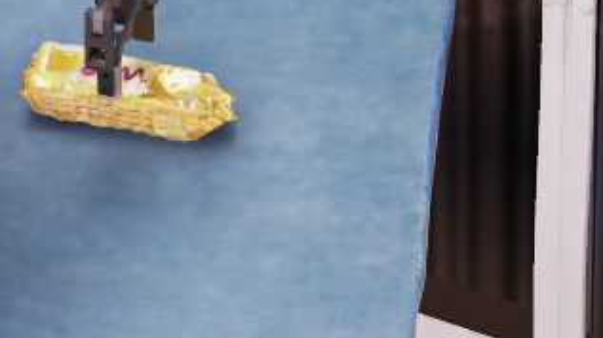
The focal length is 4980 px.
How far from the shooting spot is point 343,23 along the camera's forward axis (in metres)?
4.64

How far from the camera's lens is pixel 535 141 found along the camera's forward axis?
509.9 centimetres

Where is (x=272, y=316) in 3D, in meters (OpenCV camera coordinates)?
(-0.025, 0.127, 4.309)

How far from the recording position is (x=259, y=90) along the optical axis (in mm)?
4560

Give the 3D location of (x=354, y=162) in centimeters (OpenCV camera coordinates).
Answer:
(4.8, -0.6, 447.4)

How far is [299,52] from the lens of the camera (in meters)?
4.60

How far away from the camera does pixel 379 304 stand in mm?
4318

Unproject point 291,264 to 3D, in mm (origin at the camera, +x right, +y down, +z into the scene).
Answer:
(-8, 84, 4363)

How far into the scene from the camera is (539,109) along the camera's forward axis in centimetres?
507.1

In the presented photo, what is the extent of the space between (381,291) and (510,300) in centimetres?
92.9

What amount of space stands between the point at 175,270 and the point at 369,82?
317mm

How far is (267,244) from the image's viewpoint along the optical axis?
438.6cm

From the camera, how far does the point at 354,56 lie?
459.7 cm

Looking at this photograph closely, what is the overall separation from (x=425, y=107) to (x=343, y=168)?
115 mm

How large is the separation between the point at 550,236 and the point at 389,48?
1.986ft

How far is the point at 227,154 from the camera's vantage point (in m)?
4.49
